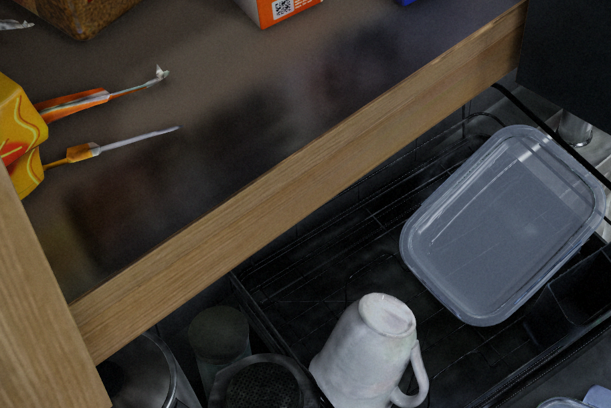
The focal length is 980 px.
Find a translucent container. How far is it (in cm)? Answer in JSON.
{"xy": [533, 186], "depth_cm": 105.5}
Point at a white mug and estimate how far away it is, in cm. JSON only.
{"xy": [369, 350], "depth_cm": 91.7}
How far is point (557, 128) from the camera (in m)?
1.290
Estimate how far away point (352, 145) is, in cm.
55.4
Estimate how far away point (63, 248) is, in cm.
47.7
